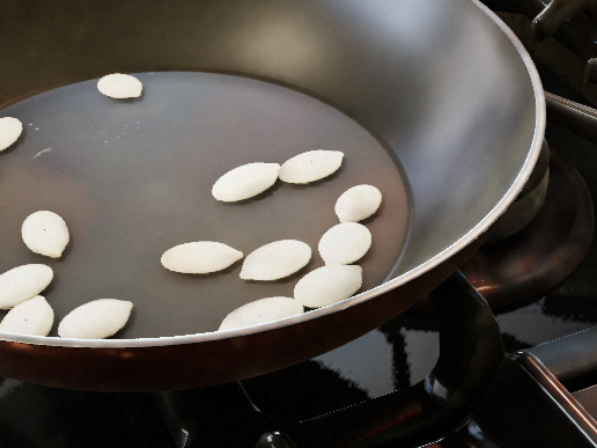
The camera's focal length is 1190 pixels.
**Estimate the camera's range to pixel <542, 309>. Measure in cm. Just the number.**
38.4

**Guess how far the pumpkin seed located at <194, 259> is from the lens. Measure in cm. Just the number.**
30.3

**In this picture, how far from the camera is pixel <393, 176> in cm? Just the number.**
33.9

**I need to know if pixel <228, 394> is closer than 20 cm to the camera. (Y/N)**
N.

